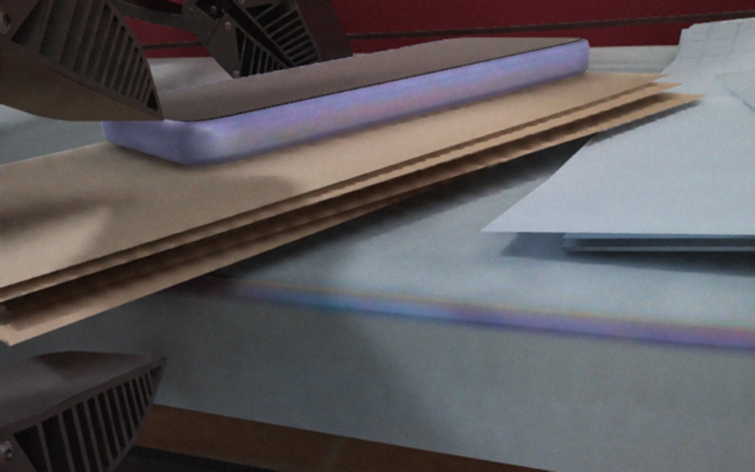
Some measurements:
In the wrist camera, up or down from the end effector centerline, how far is the surface at (x=724, y=25)? In inches, please. No need to be exact. Up by 4 in
How much further along its pointing direction must the tool tip go to reach the level of the surface at (x=448, y=113)? In inches, please. No need to be exact. 3 in
how to center the jaws on the surface at (x=448, y=113)? left or right, up or down, how much
In inches, please. No need to be exact. Right by 3 in and up by 2 in
